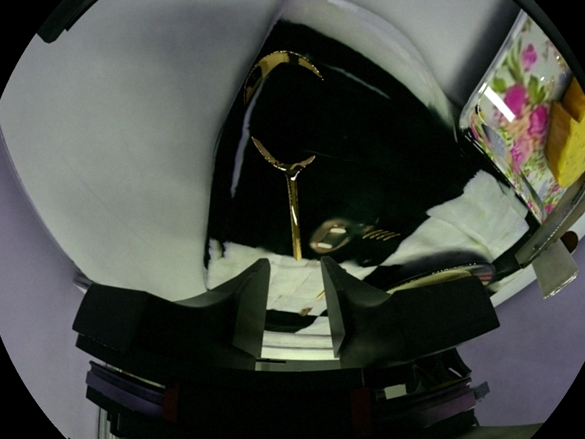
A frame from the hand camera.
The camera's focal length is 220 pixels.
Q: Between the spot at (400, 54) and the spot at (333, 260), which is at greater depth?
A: In terms of distance to the camera, between the spot at (400, 54) and the spot at (333, 260) the larger belongs to the spot at (333, 260).
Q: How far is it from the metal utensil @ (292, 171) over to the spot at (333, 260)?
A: distance from the metal utensil @ (292, 171) to the spot at (333, 260) is roughly 5.8 cm
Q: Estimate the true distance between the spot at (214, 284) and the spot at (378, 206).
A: The Euclidean distance from the spot at (214, 284) to the spot at (378, 206) measures 19.0 cm.
